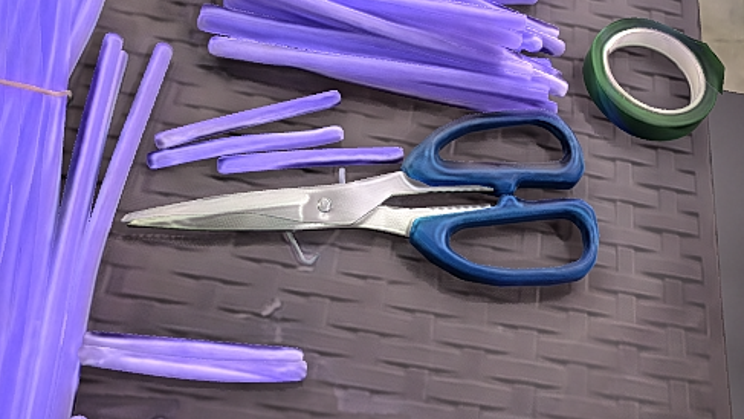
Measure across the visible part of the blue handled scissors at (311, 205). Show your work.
Actual size ≈ 14.5 cm
Opposite edges: (136, 211), (519, 198)
Size in the image = √((519 − 136)² + (211 − 198)²) = 383 px
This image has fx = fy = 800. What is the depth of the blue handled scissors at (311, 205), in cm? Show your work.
Depth = focal length × actual size / size in the image = 800 × 14.5 / 383 = 30.3 cm
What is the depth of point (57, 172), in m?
0.289
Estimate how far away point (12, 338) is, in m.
0.258
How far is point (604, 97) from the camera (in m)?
0.356
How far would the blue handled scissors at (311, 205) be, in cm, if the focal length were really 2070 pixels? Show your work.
Depth = focal length × actual size / size in the image = 2070 × 14.5 / 383 = 78.4 cm
